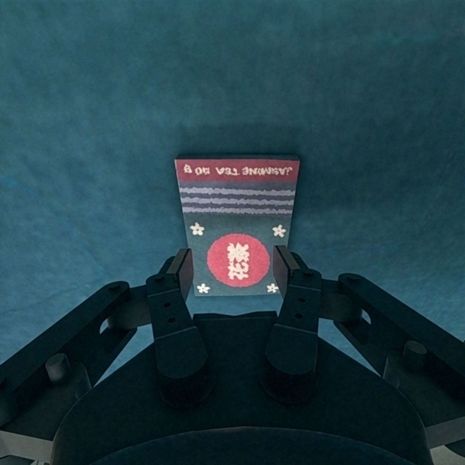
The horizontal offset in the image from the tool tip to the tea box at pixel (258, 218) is 2 centimeters right.
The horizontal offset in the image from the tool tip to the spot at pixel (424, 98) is 14 centimeters right.
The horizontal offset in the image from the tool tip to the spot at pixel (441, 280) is 24 centimeters right.
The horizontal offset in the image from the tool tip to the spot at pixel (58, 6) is 11 centimeters left.
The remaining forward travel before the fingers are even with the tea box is 6 centimeters.
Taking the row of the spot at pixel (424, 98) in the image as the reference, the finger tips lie below it.
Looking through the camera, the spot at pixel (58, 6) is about 14 centimeters away.
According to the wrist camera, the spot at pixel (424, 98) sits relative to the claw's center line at 11 centimeters up.
